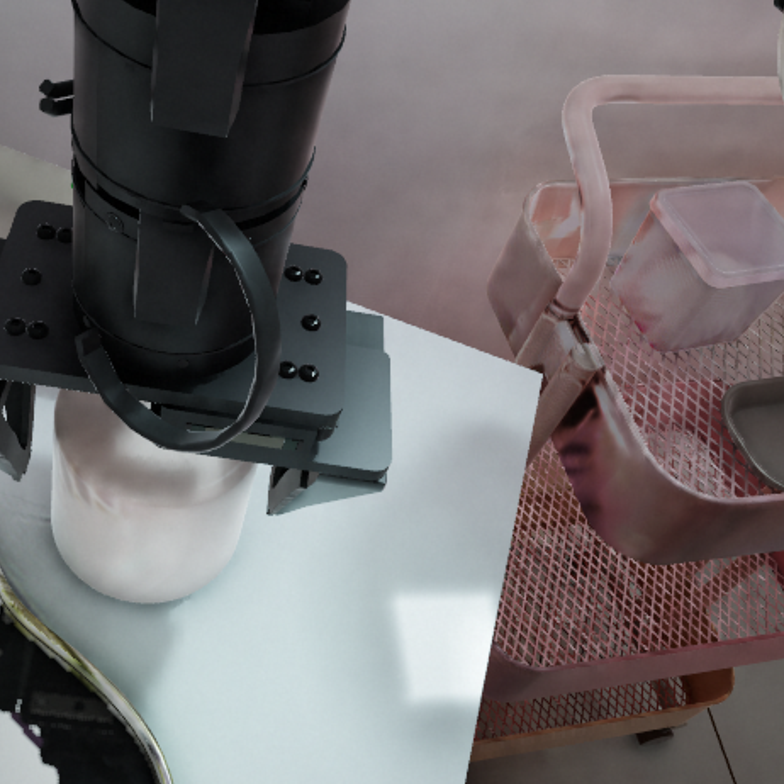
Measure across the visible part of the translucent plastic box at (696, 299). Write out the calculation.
Real size ~ 11.5 cm
Opposite edges: (619, 264), (751, 325)
Apparent size = sqrt((751 - 619)**2 + (325 - 264)**2) = 145 px
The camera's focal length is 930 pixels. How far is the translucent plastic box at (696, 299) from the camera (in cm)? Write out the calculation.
Depth = focal length * real size / apparent size = 930 * 11.5 / 145 = 73.8 cm
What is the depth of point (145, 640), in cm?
37.8
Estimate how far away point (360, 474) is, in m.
0.268
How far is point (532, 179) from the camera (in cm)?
81.7
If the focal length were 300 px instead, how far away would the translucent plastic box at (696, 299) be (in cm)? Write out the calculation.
Depth = focal length * real size / apparent size = 300 * 11.5 / 145 = 23.8 cm
